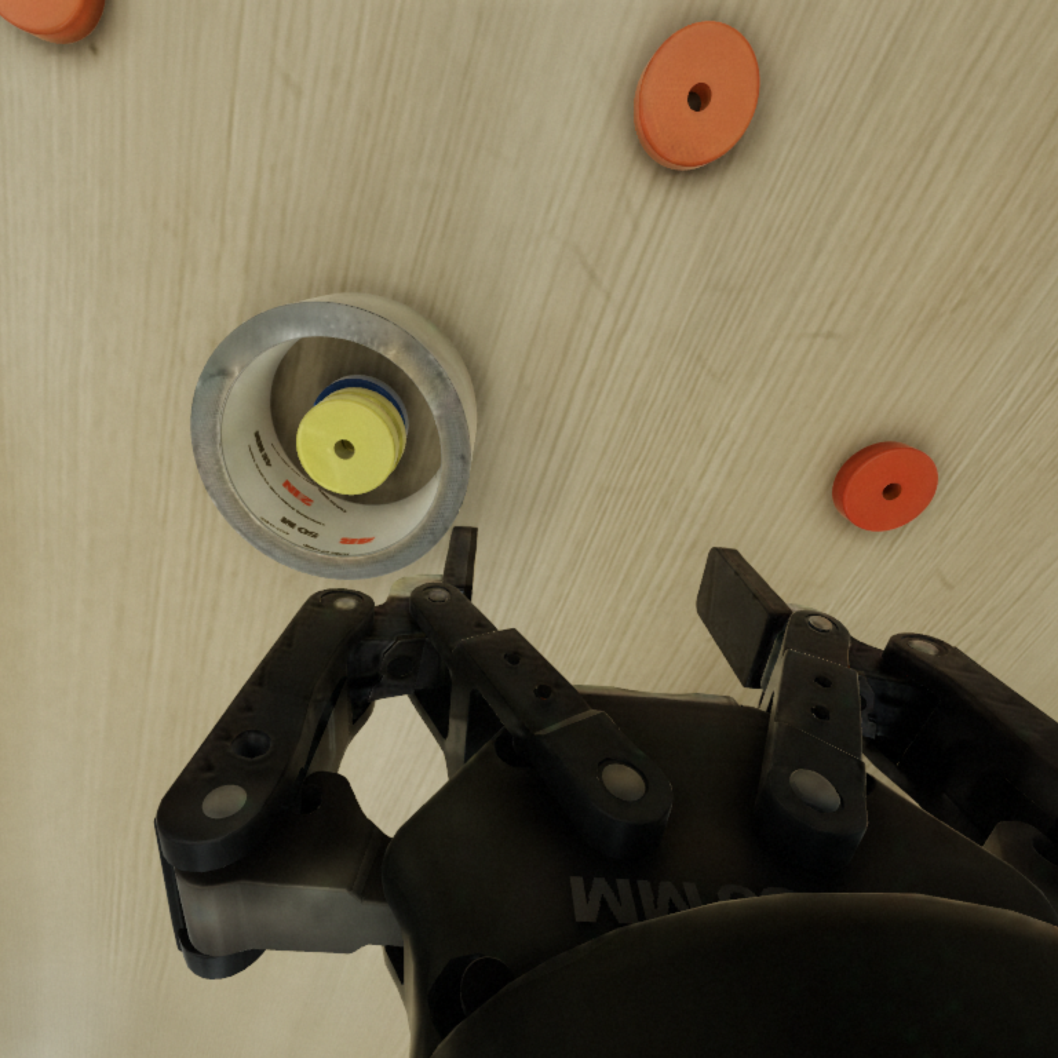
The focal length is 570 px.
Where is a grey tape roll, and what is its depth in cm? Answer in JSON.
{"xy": [299, 535], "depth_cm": 21.0}
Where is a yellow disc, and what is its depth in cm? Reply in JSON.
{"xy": [380, 458], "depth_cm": 20.7}
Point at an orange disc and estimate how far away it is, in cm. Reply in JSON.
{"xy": [864, 485], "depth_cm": 22.9}
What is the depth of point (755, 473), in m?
0.239
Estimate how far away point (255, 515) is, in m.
0.200
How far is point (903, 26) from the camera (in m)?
0.176
